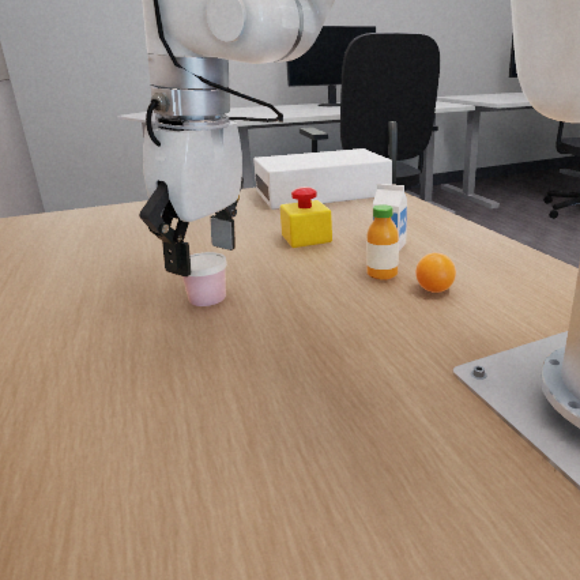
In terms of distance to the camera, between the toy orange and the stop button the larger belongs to the stop button.
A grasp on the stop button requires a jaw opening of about 0.084 m.
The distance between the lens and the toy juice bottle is 0.624 m.
